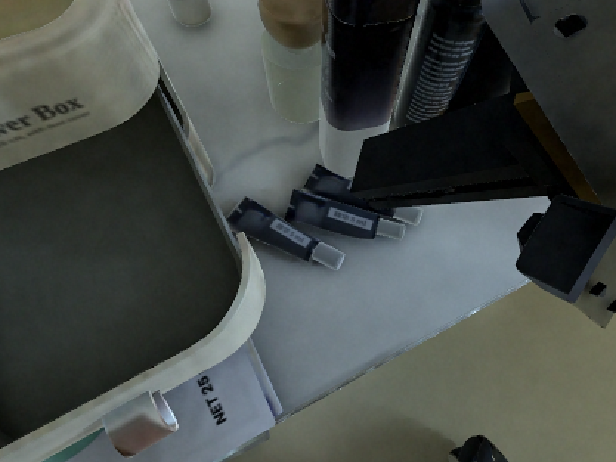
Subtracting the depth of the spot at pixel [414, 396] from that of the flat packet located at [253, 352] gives -69.2 cm.
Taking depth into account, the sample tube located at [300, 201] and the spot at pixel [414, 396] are 81.0 cm apart.
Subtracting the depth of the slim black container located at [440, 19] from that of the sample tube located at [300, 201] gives 7.0 cm.
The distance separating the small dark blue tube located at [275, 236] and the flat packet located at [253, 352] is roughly 7.6 cm.
